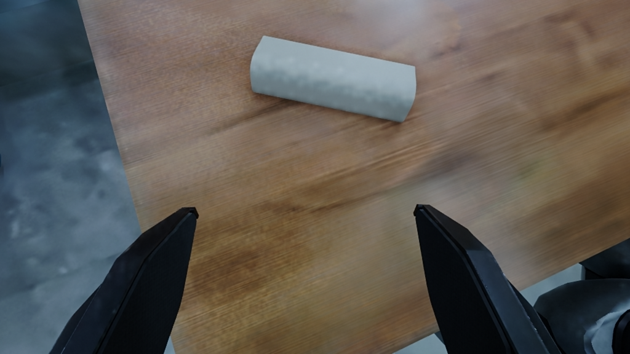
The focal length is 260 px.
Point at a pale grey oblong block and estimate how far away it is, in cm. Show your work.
Pixel: (298, 83)
Edges: (251, 62), (415, 95)
Size in pixels = √((415 − 251)² + (95 − 62)²) = 167 px
Physical size ≈ 16.6 cm
Distance from the camera = focal length × physical size / size in pixels = 260 × 16.6 / 167 = 25.8 cm
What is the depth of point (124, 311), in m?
0.061
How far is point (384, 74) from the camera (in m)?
0.267
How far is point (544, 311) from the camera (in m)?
0.321
